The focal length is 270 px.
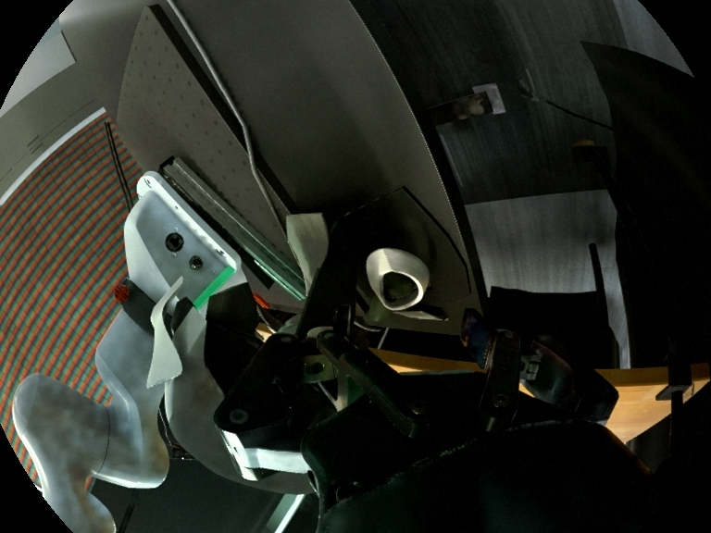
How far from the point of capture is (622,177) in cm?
55.7

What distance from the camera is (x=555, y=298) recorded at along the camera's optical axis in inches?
45.36

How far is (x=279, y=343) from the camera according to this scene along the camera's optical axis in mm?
102

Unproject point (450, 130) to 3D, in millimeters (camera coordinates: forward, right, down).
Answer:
(882, 360, -518)

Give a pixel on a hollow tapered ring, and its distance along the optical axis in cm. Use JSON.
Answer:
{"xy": [407, 269], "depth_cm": 19.0}

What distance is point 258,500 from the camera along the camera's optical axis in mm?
920

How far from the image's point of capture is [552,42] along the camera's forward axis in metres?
0.452

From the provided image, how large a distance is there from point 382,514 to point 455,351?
56.85 inches

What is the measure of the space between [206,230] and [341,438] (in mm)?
282

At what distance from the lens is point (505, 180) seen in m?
0.920

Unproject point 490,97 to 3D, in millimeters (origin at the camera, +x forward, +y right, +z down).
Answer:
(713, 464, -582)

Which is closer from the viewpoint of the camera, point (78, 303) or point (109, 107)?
point (109, 107)

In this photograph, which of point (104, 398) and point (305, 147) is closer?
point (305, 147)

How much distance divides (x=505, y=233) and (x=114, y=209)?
1.664 m

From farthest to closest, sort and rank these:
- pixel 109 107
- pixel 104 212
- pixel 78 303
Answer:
1. pixel 104 212
2. pixel 78 303
3. pixel 109 107

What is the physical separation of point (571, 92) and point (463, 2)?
45.1 centimetres

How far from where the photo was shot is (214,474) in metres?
0.770

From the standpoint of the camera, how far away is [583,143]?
2.075 feet
